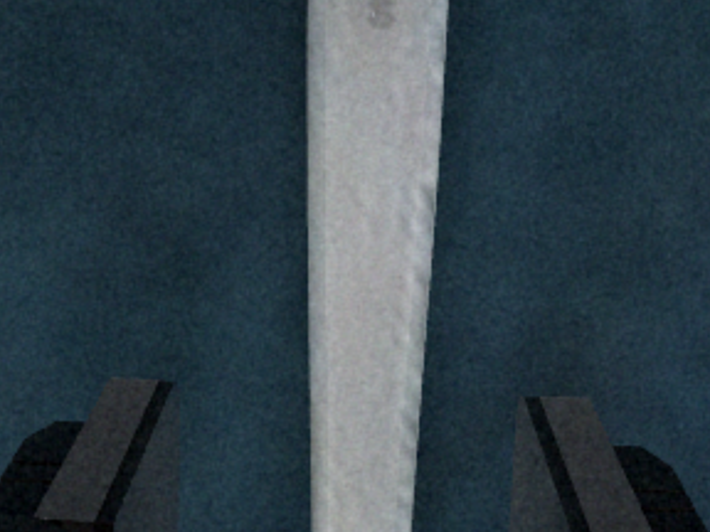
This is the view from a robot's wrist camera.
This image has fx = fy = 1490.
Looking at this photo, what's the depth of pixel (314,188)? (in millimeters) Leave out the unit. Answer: 164
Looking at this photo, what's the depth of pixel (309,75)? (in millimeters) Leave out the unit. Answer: 161
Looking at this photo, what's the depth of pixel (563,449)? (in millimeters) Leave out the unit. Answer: 138
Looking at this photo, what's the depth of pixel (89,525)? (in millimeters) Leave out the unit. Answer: 119
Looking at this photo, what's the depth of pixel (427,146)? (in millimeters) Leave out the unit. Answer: 162
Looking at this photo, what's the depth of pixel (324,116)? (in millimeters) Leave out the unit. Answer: 161
